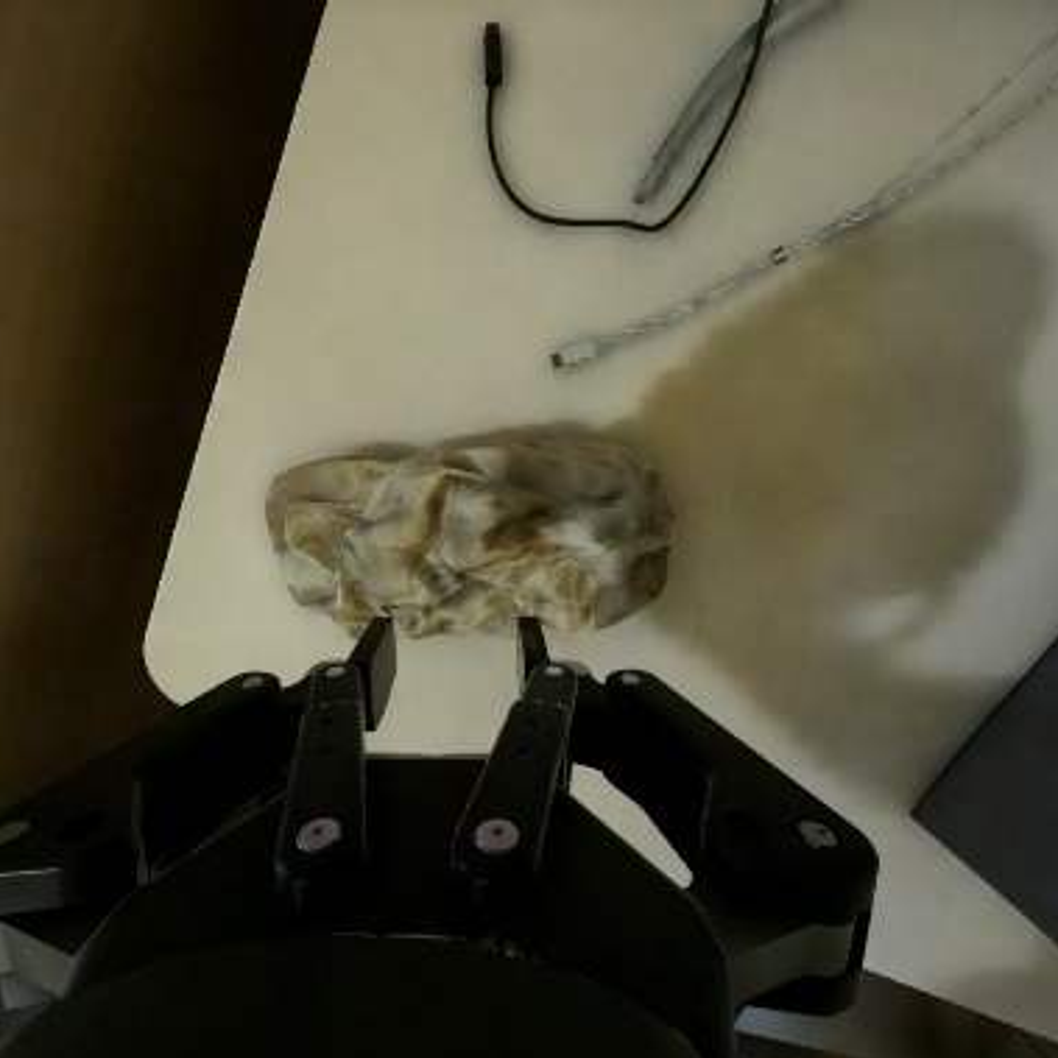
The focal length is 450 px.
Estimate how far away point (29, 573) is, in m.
0.314
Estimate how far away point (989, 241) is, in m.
0.269
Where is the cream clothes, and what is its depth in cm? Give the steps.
Pixel: (568, 540)
Opposite edges: (277, 557), (669, 528)
Apparent size = √((669 − 277)² + (557 − 528)²) = 393 px
True size ≈ 23.9 cm
Depth = focal length × true size ÷ apparent size = 450 × 23.9 ÷ 393 = 27.4 cm
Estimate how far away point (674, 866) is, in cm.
36.2
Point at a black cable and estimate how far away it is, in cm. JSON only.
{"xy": [489, 37], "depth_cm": 24.7}
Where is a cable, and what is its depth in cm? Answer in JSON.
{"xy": [568, 355], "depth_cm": 27.4}
